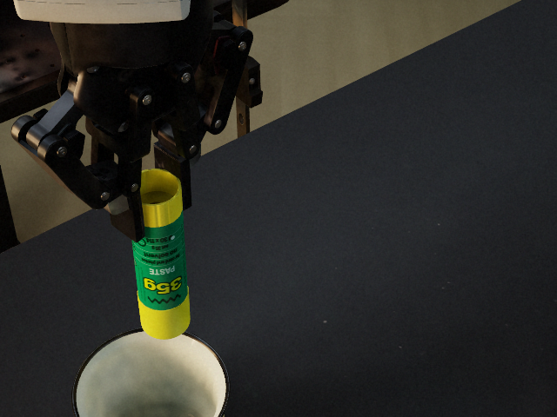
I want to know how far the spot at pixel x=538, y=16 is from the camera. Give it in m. 1.055 meters
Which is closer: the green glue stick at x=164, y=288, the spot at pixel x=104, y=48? the spot at pixel x=104, y=48
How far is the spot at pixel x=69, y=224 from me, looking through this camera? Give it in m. 0.822 meters
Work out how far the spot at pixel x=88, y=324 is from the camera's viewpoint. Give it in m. 0.750 meters
